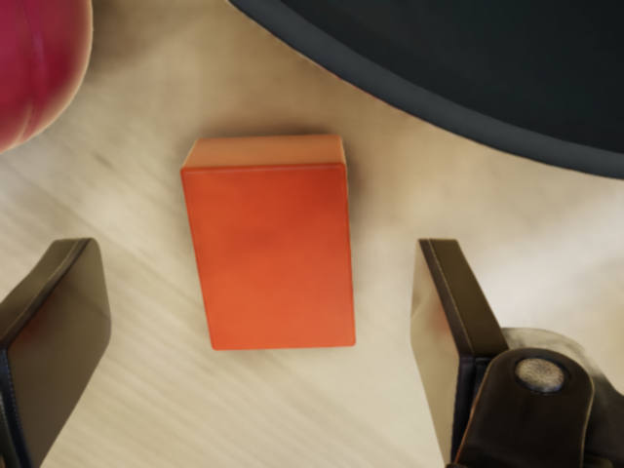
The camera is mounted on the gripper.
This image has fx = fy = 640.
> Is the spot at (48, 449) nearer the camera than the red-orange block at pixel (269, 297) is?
yes
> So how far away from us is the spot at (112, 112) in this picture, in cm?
About 12.5 cm.
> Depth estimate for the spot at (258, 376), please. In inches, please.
Around 6.0 in.
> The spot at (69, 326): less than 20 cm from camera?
yes
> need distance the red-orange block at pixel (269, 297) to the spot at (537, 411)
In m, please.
About 0.061 m.
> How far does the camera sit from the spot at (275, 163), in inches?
About 4.4 in from the camera.
